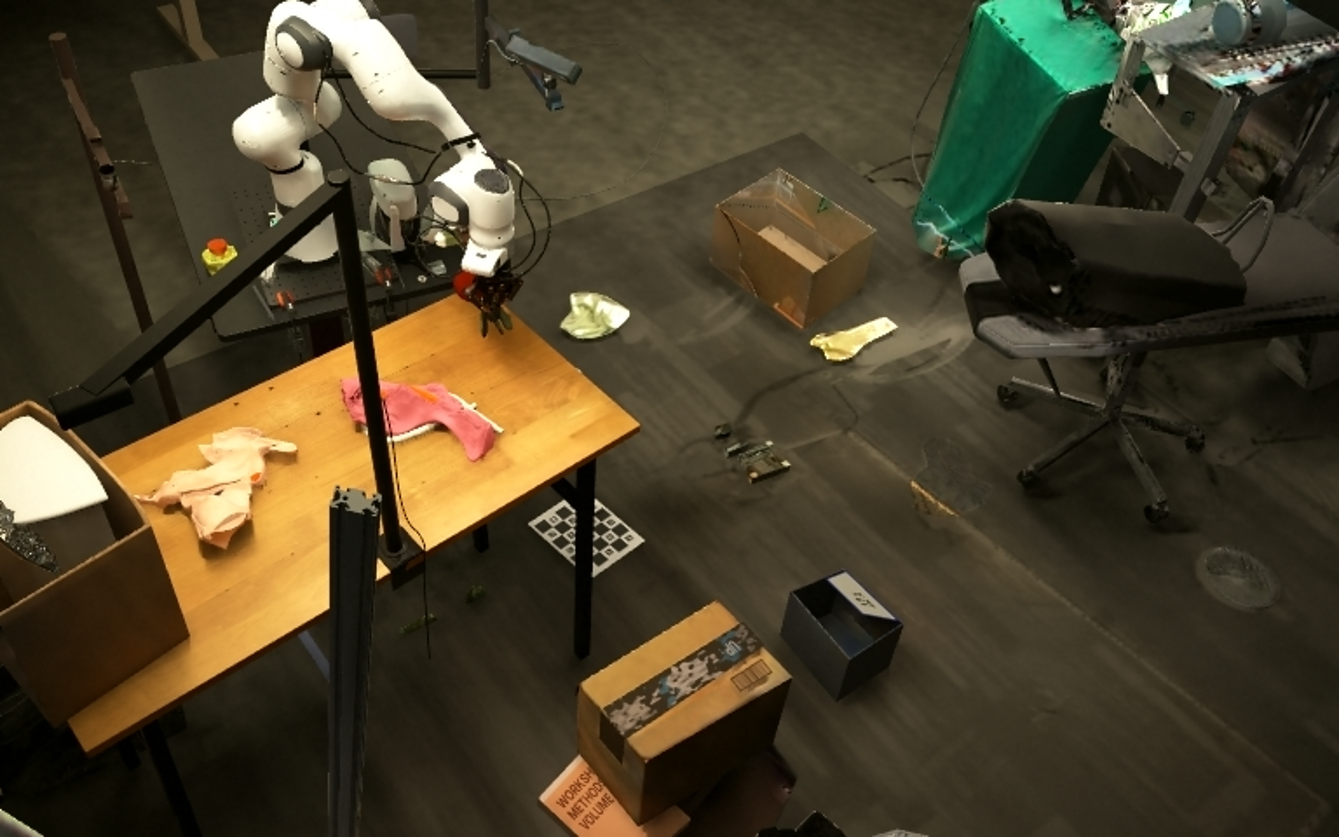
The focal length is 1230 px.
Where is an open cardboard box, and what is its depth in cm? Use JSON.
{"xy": [112, 595], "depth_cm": 199.3}
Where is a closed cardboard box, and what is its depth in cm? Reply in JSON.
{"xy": [652, 715], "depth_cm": 222.9}
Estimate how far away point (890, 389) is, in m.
4.058
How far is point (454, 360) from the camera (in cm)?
273.8
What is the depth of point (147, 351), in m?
1.508
